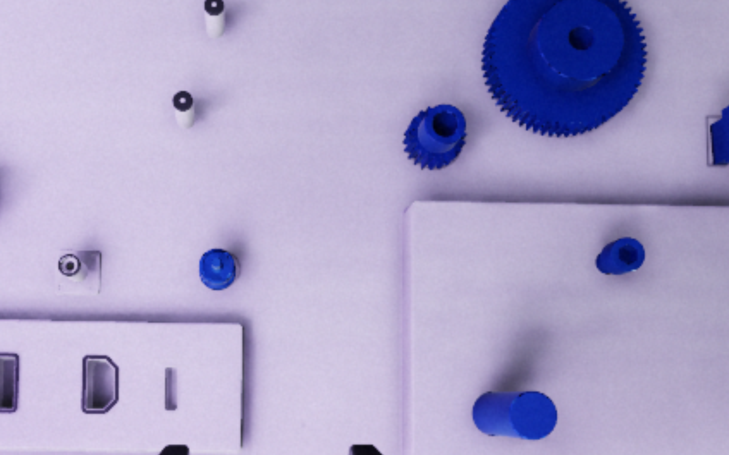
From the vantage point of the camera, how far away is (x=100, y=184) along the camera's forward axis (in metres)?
0.282

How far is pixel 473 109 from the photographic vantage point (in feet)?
1.041

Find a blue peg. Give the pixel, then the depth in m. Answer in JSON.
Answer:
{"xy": [530, 414], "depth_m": 0.241}

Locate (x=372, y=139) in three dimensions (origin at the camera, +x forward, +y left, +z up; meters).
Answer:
(0.307, 0.000, 0.033)

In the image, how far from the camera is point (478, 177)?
311 millimetres

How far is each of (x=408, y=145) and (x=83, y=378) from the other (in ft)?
0.515

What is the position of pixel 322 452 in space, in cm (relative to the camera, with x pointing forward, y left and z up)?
(27.2, 1.7, -8.9)

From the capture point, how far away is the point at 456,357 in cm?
27.7

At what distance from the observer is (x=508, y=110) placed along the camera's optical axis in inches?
12.57

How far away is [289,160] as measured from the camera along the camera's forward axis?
29.8 cm

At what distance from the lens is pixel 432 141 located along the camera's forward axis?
290 mm

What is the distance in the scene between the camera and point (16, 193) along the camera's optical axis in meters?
0.275
